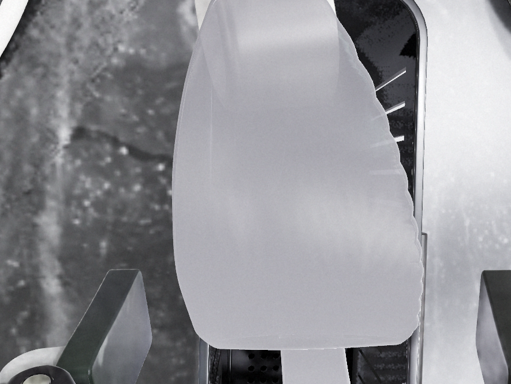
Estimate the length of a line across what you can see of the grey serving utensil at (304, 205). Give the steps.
Real size ≈ 5.0 cm
Opposite edges: (172, 229), (407, 188)
Size in pixels = √((407 - 172)² + (229 - 188)²) = 239 px
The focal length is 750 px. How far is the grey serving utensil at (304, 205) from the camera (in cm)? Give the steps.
Depth = focal length × real size / size in pixels = 750 × 5.0 / 239 = 15.7 cm
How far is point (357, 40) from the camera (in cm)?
26.7
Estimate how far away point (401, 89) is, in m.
0.226
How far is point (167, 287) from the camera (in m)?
0.307
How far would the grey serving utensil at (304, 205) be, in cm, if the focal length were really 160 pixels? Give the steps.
Depth = focal length × real size / size in pixels = 160 × 5.0 / 239 = 3.3 cm
